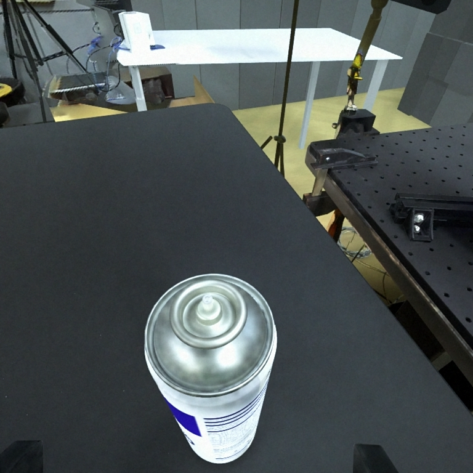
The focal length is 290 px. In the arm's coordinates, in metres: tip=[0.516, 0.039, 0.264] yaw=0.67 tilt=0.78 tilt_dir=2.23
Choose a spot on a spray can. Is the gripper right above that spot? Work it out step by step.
Spray can: at (215, 411)
Where the gripper would land: below the image
Error right in the image: about 0.003 m
Error up in the image: about 0.013 m
Image right, in the arm's axes = (cos(yaw), sin(yaw)) = (cos(0.67), sin(0.67)) = (0.784, 0.621)
Image up, in the arm's axes = (-sin(yaw), cos(yaw)) = (-0.621, 0.784)
Move = error right * image right + error up * image up = 0.003 * (0.784, 0.621) + 0.013 * (-0.621, 0.784) = (-0.006, 0.012) m
Goal = tip + move = (0.516, 0.039) + (-0.006, 0.012) = (0.510, 0.051) m
Length of the move = sqrt((-0.006)^2 + 0.012^2) = 0.013 m
Lined up (within 0.02 m)? 0.013 < 0.02, so yes
